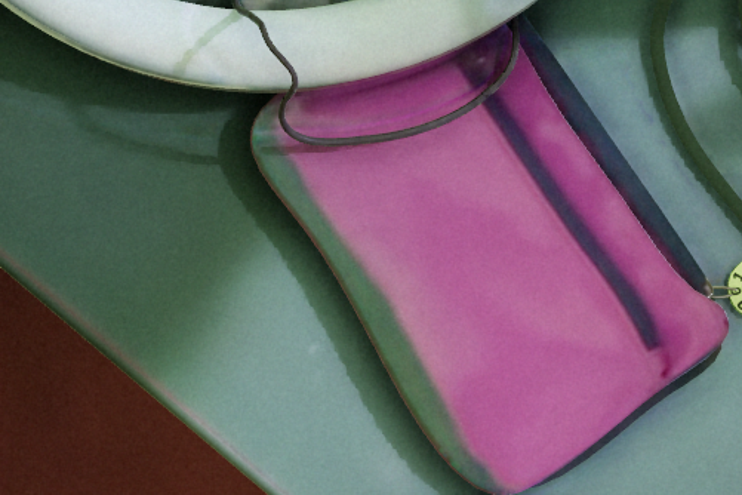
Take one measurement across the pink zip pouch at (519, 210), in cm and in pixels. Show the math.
Physical size ≈ 10.7 cm
Edges: (364, 327), (613, 140)
Apparent size = √((613 - 364)² + (327 - 140)²) = 311 px
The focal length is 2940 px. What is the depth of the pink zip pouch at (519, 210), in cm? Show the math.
Depth = focal length · physical size / apparent size = 2940 · 10.7 / 311 = 101.2 cm
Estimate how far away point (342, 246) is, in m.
1.004
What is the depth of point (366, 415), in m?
1.010
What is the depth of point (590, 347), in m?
0.995
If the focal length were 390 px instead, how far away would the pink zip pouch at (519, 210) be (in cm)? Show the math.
Depth = focal length · physical size / apparent size = 390 · 10.7 / 311 = 13.4 cm
